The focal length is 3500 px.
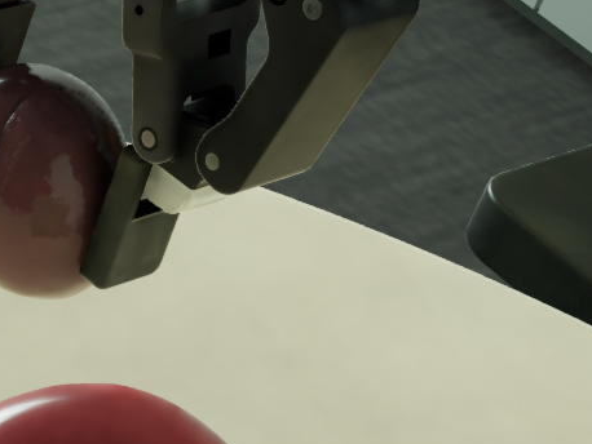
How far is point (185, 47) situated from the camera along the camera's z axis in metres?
0.768

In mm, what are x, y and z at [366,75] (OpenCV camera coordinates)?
(15, -32, 760)

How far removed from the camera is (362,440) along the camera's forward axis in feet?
2.867

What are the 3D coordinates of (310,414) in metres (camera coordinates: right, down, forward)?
(0.004, 0.048, 0.875)

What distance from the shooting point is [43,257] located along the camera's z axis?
31.32 inches

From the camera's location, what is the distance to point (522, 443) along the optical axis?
0.898 m

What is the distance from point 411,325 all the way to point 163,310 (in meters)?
0.073

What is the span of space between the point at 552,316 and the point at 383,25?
0.227 meters

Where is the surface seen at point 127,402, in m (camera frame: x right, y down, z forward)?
(-0.029, 0.031, 0.604)

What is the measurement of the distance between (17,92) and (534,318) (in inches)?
8.18

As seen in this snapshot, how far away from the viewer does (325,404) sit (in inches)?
34.70

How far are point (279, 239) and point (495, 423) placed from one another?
0.082m

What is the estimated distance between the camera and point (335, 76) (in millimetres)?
749

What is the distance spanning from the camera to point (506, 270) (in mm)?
1135

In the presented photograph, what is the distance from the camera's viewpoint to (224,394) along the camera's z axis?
0.870 m

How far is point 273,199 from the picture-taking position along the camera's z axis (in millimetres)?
955
